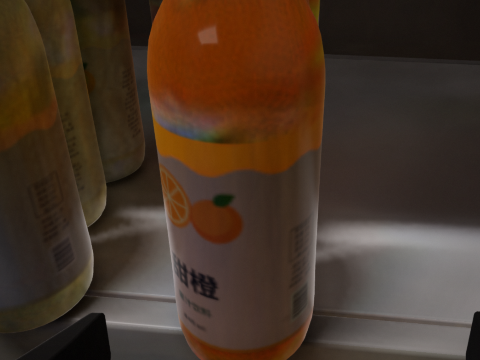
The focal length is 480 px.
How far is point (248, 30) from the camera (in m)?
0.150
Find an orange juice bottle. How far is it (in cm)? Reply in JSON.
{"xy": [230, 92], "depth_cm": 15.4}
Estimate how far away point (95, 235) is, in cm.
31.7
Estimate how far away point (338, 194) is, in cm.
36.5
